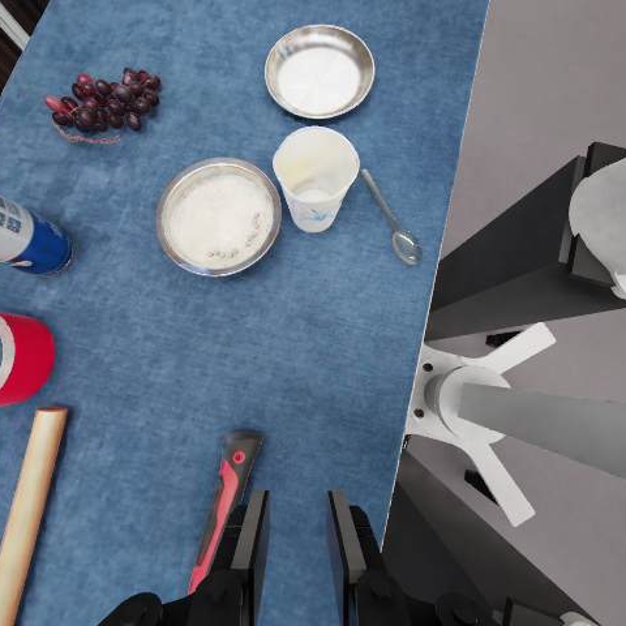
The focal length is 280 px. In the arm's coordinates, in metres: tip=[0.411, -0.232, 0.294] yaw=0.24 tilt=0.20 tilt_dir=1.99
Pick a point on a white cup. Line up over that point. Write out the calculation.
White cup: pixel (325, 175)
Going straight down, the gripper lands at: (304, 421)
Error right in the image ~ 0.026 m
Error up in the image ~ 0.264 m
Image right, in the arm's axes = (cos(yaw), sin(yaw)) = (cos(0.24), sin(0.24)) = (0.971, 0.238)
Image up, in the arm's axes = (-sin(yaw), cos(yaw)) = (-0.238, 0.971)
Move = error right * image right + error up * image up = 0.026 * (0.971, 0.238) + 0.264 * (-0.238, 0.971) = (-0.038, 0.263) m
Target = tip + move = (0.411, -0.232) + (-0.038, 0.263) = (0.373, 0.031) m
Length of the move = sqrt((-0.038)**2 + 0.263**2) = 0.266 m
Lined up already (within 0.02 m)? 0.266 >= 0.02, so no
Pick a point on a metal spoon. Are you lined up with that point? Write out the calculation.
Metal spoon: pixel (401, 243)
Going straight down, the gripper lands at: (304, 421)
Error right in the image ~ 0.114 m
Error up in the image ~ 0.197 m
Image right, in the arm's axes = (cos(yaw), sin(yaw)) = (cos(0.24), sin(0.24)) = (0.971, 0.238)
Image up, in the arm's axes = (-sin(yaw), cos(yaw)) = (-0.238, 0.971)
Move = error right * image right + error up * image up = 0.114 * (0.971, 0.238) + 0.197 * (-0.238, 0.971) = (0.064, 0.218) m
Target = tip + move = (0.411, -0.232) + (0.064, 0.218) = (0.475, -0.014) m
Length of the move = sqrt(0.064**2 + 0.218**2) = 0.227 m
Lined up (within 0.02 m)? 0.227 >= 0.02, so no
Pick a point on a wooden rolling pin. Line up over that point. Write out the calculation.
Wooden rolling pin: pixel (22, 534)
Going straight down, the gripper lands at: (304, 421)
Error right in the image ~ -0.269 m
Error up in the image ~ -0.099 m
Image right, in the arm's axes = (cos(yaw), sin(yaw)) = (cos(0.24), sin(0.24)) = (0.971, 0.238)
Image up, in the arm's axes = (-sin(yaw), cos(yaw)) = (-0.238, 0.971)
Move = error right * image right + error up * image up = -0.269 * (0.971, 0.238) + (-0.099) * (-0.238, 0.971) = (-0.238, -0.160) m
Target = tip + move = (0.411, -0.232) + (-0.238, -0.160) = (0.173, -0.392) m
Length of the move = sqrt((-0.238)**2 + (-0.160)**2) = 0.287 m
Lined up already (within 0.02 m)? 0.287 >= 0.02, so no
